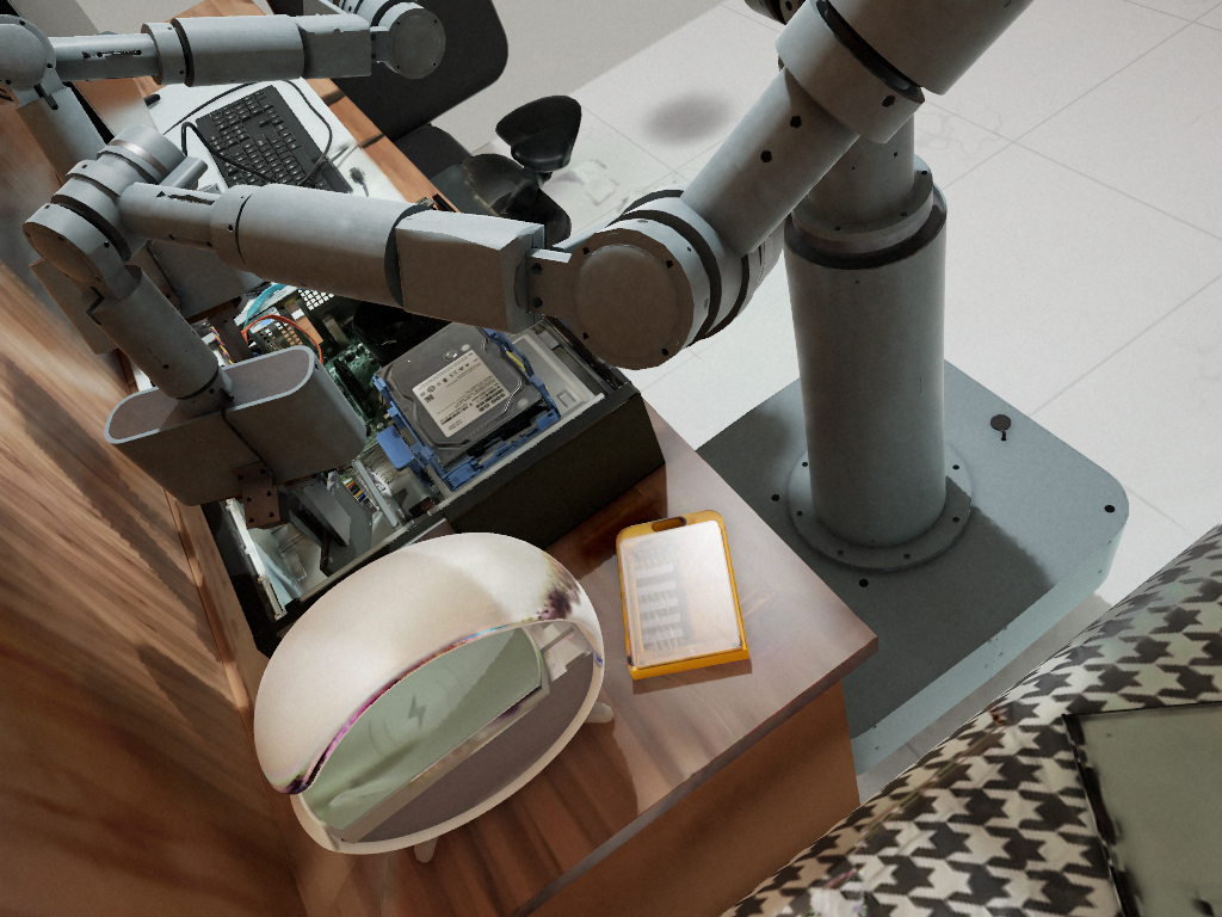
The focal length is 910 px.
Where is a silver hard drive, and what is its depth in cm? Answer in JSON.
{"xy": [464, 413], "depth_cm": 75.8}
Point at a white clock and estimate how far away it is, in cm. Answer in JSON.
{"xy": [476, 670], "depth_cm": 61.3}
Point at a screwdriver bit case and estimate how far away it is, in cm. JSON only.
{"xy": [680, 596], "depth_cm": 72.1}
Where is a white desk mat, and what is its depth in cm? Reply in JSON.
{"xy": [352, 155], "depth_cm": 130.6}
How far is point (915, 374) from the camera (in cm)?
98.9
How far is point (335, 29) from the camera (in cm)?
80.8
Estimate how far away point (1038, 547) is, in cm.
118.6
